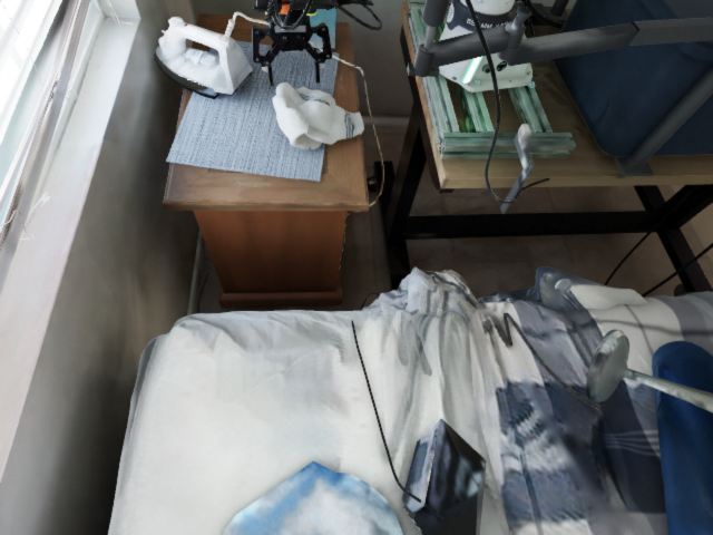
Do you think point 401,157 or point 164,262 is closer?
point 164,262

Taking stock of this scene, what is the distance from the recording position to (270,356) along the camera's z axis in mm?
726

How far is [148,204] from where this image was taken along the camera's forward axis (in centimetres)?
102.2

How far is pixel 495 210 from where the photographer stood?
1746 mm

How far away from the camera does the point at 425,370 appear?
739 millimetres

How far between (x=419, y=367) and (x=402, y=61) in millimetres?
1333

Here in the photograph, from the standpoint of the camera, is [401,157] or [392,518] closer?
[392,518]

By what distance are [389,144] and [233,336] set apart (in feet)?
4.43

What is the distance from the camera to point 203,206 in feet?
2.93

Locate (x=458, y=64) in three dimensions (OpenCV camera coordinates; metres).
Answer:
(0.212, -0.422, 0.899)

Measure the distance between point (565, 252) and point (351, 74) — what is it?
1084 millimetres

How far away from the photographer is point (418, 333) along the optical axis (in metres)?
0.77

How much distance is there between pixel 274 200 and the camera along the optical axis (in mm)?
903

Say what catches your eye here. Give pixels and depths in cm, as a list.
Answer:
- white towel (316, 123): 94.9 cm
- white clothes iron (204, 66): 100.6 cm

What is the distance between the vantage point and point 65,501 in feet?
2.17

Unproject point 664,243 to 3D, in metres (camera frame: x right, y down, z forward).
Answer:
(1.160, -0.090, 1.630)

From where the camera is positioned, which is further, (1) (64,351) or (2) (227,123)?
(2) (227,123)

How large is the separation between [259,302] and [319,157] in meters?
0.57
